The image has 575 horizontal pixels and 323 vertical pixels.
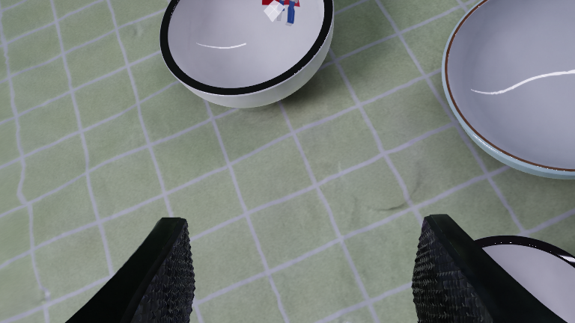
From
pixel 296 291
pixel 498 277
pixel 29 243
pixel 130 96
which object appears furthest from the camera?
pixel 130 96

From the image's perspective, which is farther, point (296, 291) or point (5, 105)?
point (5, 105)

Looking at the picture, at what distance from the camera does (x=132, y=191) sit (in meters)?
0.361

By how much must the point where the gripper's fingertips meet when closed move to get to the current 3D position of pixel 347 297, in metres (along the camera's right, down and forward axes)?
(0.030, 0.057, 0.177)

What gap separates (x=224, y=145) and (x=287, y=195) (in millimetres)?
59

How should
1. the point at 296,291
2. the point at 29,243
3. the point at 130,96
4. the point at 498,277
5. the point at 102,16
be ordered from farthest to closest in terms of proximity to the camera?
the point at 102,16 > the point at 130,96 > the point at 29,243 > the point at 296,291 > the point at 498,277

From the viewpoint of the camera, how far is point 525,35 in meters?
0.331

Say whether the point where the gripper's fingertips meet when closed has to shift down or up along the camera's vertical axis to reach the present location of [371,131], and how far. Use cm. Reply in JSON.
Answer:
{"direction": "up", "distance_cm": 3.9}

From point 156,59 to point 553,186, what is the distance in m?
0.285

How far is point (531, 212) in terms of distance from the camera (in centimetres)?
30.1

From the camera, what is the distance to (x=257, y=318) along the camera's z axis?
1.013 feet

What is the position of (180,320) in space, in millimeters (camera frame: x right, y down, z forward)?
(-23, 34, 115)

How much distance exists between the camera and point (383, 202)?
0.322m

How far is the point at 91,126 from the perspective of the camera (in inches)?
15.45

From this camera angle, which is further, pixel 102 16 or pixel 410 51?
pixel 102 16

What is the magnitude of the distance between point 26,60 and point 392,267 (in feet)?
1.087

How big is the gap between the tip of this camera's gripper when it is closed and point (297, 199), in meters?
0.209

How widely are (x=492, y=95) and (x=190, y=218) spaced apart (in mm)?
202

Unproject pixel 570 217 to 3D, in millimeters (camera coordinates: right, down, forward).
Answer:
(155, 31, 294)

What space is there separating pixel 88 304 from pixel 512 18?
31.3cm

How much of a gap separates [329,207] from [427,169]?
2.50 inches

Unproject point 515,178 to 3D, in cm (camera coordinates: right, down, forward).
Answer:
(13.2, 1.0, 31.1)

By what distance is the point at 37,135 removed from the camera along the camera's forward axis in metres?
0.400

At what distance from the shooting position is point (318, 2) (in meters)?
0.346

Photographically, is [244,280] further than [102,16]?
No

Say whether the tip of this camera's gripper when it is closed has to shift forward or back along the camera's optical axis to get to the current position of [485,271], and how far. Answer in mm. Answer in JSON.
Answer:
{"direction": "back", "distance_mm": 27}

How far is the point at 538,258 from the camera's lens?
229mm
